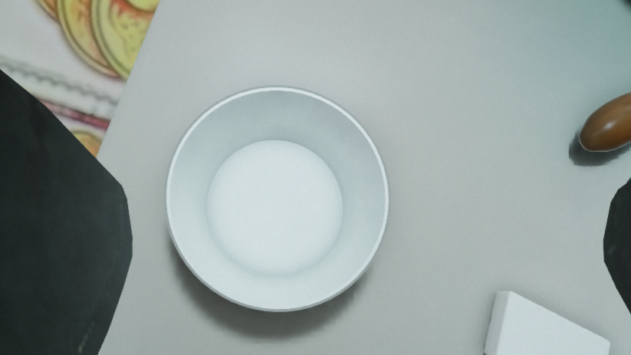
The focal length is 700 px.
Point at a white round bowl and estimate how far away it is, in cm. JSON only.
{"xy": [262, 229], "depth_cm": 42.6}
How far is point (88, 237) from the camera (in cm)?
7.9
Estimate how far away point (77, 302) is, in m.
0.075
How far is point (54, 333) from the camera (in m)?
0.069
